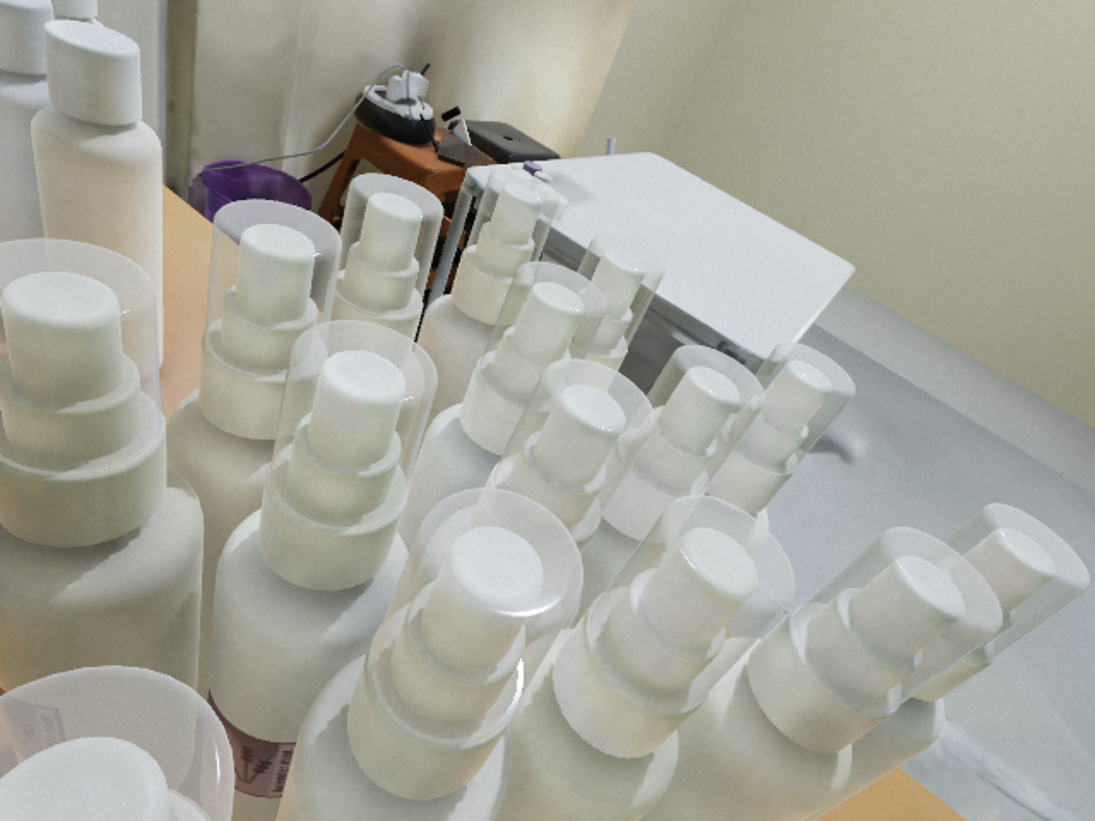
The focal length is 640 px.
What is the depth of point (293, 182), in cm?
169.2
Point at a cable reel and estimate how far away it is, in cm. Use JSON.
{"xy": [397, 117], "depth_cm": 150.5}
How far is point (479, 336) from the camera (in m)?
0.202
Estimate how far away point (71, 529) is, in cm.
9.8
